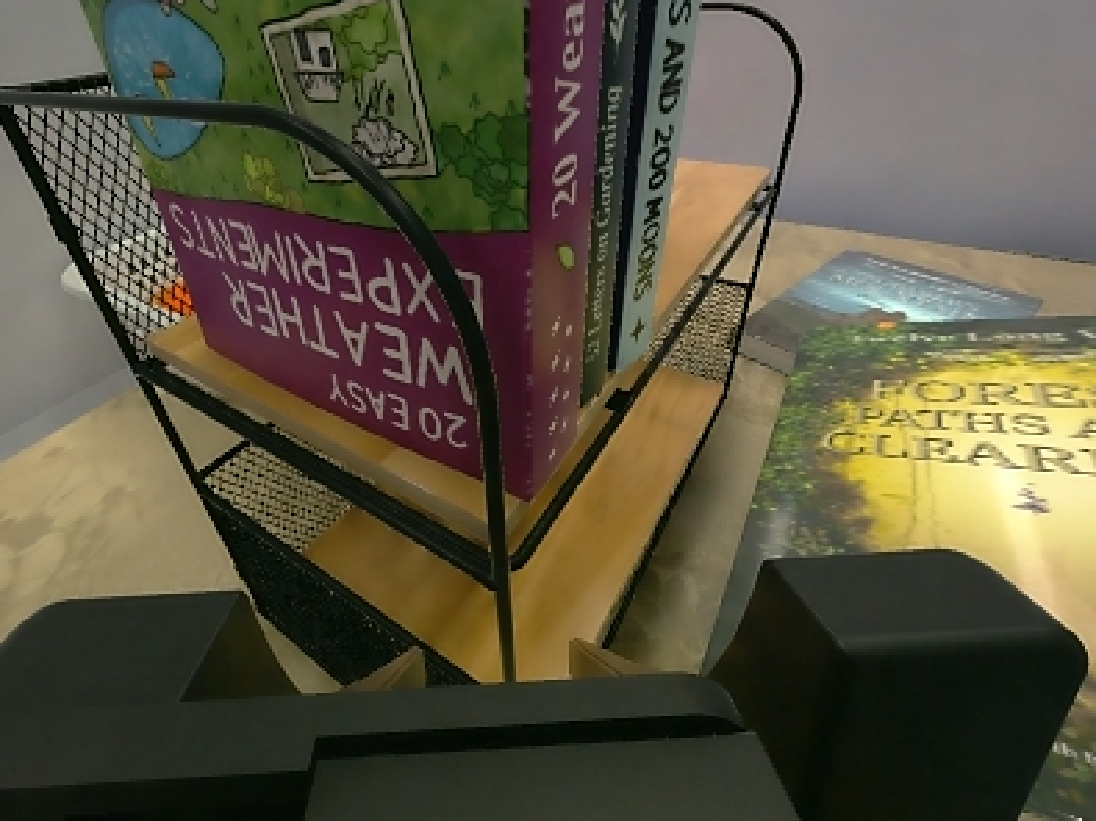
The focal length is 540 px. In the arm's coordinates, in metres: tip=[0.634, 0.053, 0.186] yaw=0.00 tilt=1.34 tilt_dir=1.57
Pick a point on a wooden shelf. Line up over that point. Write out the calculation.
Wooden shelf: pixel (489, 617)
Going straight down, the gripper lands at: (505, 794)
Gap right in the picture: about -0.001 m
Gap up in the picture: about 0.067 m
Picture right, in the arm's axes = (cos(yaw), sin(yaw)) = (cos(0.00), sin(0.00)) = (1.000, 0.000)
Picture up, in the arm's axes = (-sin(yaw), cos(yaw)) = (0.000, 1.000)
Move = gap right * picture right + gap up * picture up = -0.001 * (1.000, 0.000) + 0.067 * (0.000, 1.000) = (-0.001, 0.067) m
Target = tip + move = (0.634, 0.053) + (-0.001, 0.067) = (0.633, 0.120) m
Distance to move = sqrt((-0.001)^2 + 0.067^2) = 0.067 m
Lined up before the move (within 0.02 m)? 0.067 >= 0.02, so no
